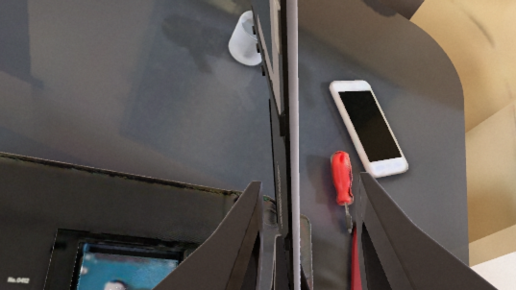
Left or right of the claw is the red screwdriver at (341, 175)? Confirmed: right.
Which is nearer the gripper: the spot at (313, 98), or the spot at (263, 273)? The spot at (263, 273) sits closer.
What forward distance along the tool axis separates the fingertips from the red screwdriver at (341, 175) (inches)? The red screwdriver at (341, 175): 10.8 inches.
What advance is still needed to bring the fingertips level with the spot at (12, 35) (inches)? About 11.7 inches.
which way to nudge the arm for the spot at (12, 35), left or right It's left for the spot at (12, 35).
